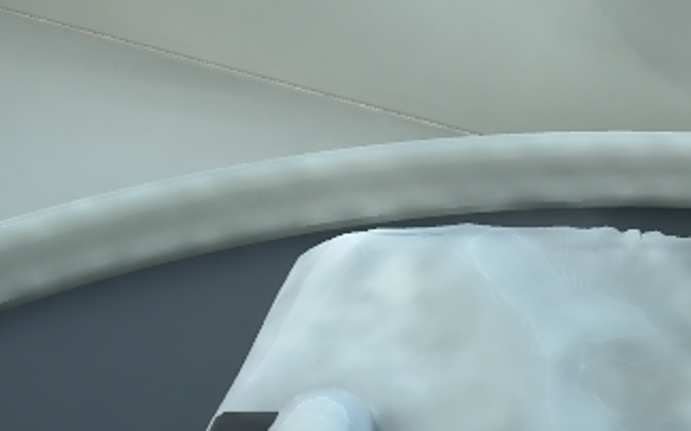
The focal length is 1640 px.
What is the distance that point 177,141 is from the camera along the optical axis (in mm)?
417

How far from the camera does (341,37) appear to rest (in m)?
0.42

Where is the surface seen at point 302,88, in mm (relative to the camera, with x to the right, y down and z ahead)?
(-11, -34, 438)

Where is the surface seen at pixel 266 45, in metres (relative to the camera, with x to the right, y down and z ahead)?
(-0.021, -0.045, 0.438)

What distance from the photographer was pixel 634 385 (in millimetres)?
160

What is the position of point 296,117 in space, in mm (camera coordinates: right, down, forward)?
(-13, -25, 426)

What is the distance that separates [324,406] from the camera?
0.14 metres

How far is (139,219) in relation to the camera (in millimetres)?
322

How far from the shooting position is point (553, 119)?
15.66 inches

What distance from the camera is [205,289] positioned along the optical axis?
1.035 ft

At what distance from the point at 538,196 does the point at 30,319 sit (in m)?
0.10

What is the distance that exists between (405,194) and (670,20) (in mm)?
80

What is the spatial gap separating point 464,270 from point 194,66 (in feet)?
0.96

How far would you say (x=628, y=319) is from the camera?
166mm

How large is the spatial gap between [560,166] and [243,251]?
0.221ft

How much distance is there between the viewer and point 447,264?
17.0cm

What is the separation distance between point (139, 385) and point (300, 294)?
12.1 centimetres
